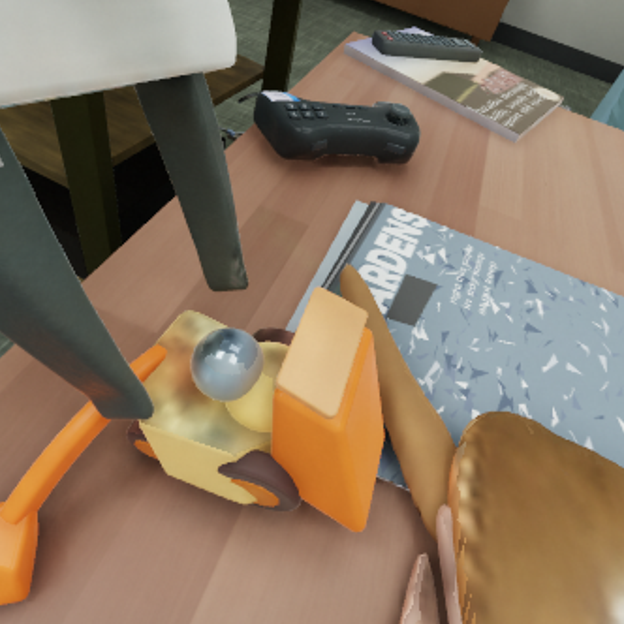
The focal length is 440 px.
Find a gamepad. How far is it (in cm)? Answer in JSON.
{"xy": [322, 121], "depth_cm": 37.7}
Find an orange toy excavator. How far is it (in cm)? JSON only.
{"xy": [205, 376], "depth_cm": 16.5}
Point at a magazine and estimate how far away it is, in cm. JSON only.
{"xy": [527, 104], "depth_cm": 59.4}
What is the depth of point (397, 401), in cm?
23.3
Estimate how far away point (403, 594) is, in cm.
19.5
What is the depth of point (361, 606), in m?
0.189
